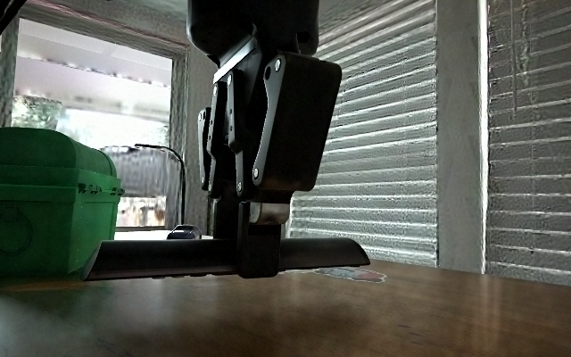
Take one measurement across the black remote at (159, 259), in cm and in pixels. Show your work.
Physical size ≈ 6.7 cm
Edges: (86, 260), (236, 258)
Size in the image = √((236 − 86)² + (260 − 258)²) = 150 px
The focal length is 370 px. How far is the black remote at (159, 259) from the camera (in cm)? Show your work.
Depth = focal length × physical size ÷ size in the image = 370 × 6.7 ÷ 150 = 16.5 cm
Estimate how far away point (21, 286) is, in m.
0.214
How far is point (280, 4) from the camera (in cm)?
17.8
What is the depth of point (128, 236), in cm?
52.0
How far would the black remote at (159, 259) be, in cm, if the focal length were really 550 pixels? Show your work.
Depth = focal length × physical size ÷ size in the image = 550 × 6.7 ÷ 150 = 24.6 cm
